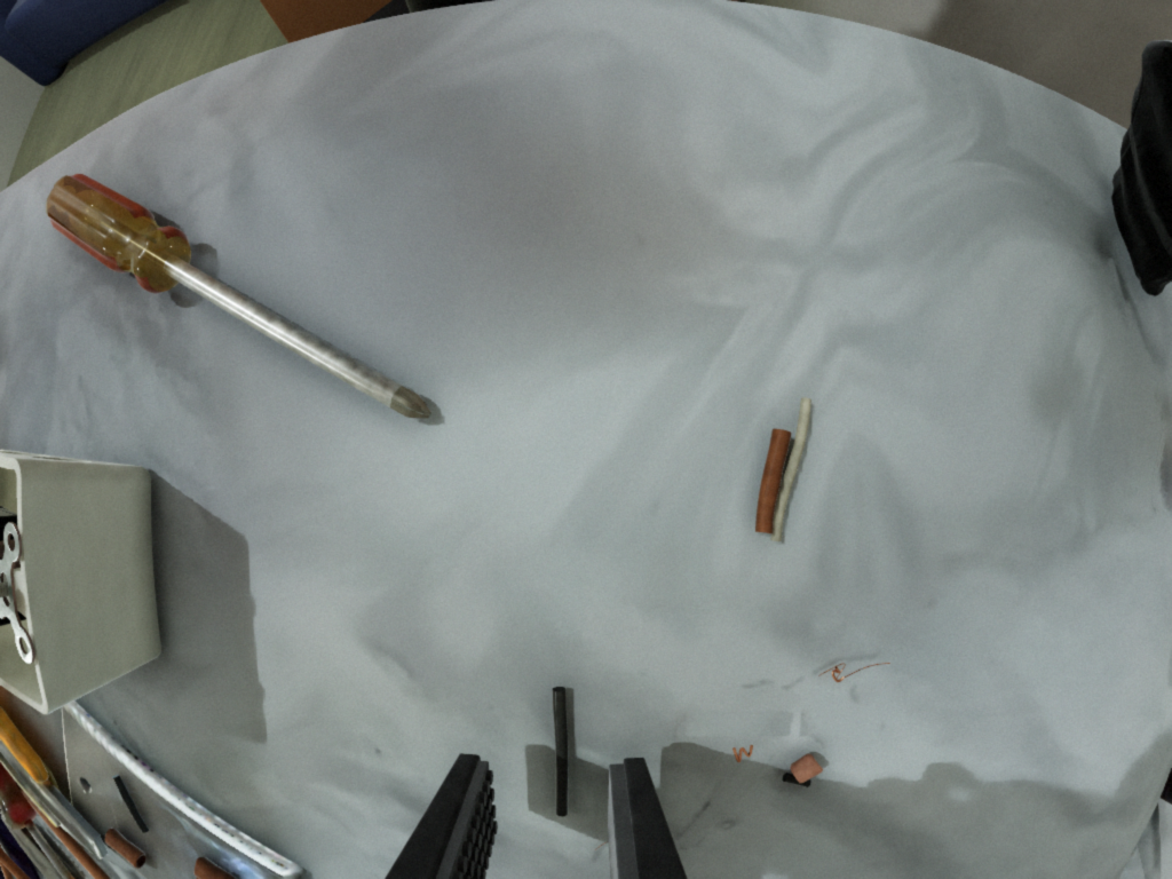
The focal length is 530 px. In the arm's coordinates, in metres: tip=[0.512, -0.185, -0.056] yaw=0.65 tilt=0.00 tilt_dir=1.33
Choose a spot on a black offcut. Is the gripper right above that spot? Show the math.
Black offcut: at (560, 768)
Going straight down, the gripper lands at: (555, 758)
Gap right in the picture: about 0.002 m
Gap up in the picture: about 0.000 m
Picture right, in the arm's axes = (cos(yaw), sin(yaw)) = (cos(0.65), sin(0.65)) = (0.796, 0.605)
Picture up, in the arm's axes = (-sin(yaw), cos(yaw)) = (-0.605, 0.796)
Move = gap right * picture right + gap up * picture up = 0.002 * (0.796, 0.605) + 0.000 * (-0.605, 0.796) = (0.002, 0.001) m
Goal = tip + move = (0.512, -0.185) + (0.002, 0.001) = (0.514, -0.184) m
Distance to move = sqrt(0.002^2 + 0.001^2) = 0.002 m
Lined up (within 0.02 m)? 0.002 < 0.02, so yes
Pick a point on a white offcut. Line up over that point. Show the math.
White offcut: at (777, 516)
Going straight down, the gripper lands at: (555, 758)
Gap right in the picture: about 0.051 m
Gap up in the picture: about 0.060 m
Picture right, in the arm's axes = (cos(yaw), sin(yaw)) = (cos(0.65), sin(0.65)) = (0.796, 0.605)
Picture up, in the arm's axes = (-sin(yaw), cos(yaw)) = (-0.605, 0.796)
Move = gap right * picture right + gap up * picture up = 0.051 * (0.796, 0.605) + 0.060 * (-0.605, 0.796) = (0.004, 0.079) m
Goal = tip + move = (0.512, -0.185) + (0.004, 0.079) = (0.516, -0.106) m
Distance to move = sqrt(0.004^2 + 0.079^2) = 0.079 m
Lined up to begin with (within 0.02 m)? 0.079 >= 0.02, so no
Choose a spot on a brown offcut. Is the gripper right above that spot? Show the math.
Brown offcut: at (778, 443)
Going straight down, the gripper lands at: (555, 758)
Gap right in the picture: about 0.051 m
Gap up in the picture: about 0.077 m
Picture right, in the arm's axes = (cos(yaw), sin(yaw)) = (cos(0.65), sin(0.65)) = (0.796, 0.605)
Picture up, in the arm's axes = (-sin(yaw), cos(yaw)) = (-0.605, 0.796)
Move = gap right * picture right + gap up * picture up = 0.051 * (0.796, 0.605) + 0.077 * (-0.605, 0.796) = (-0.006, 0.092) m
Goal = tip + move = (0.512, -0.185) + (-0.006, 0.092) = (0.506, -0.093) m
Distance to move = sqrt((-0.006)^2 + 0.092^2) = 0.092 m
Lined up (within 0.02 m)? 0.092 >= 0.02, so no
